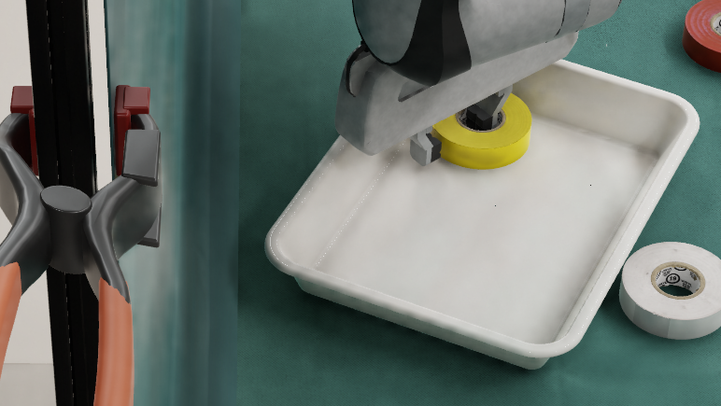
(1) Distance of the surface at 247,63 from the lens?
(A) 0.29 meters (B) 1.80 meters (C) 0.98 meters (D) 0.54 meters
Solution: B
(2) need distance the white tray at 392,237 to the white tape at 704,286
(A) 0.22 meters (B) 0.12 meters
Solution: A
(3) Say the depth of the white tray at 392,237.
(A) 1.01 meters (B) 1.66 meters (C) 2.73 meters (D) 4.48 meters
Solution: B
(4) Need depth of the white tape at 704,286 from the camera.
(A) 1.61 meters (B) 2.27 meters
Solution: A
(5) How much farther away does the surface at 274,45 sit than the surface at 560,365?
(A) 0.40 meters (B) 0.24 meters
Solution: B
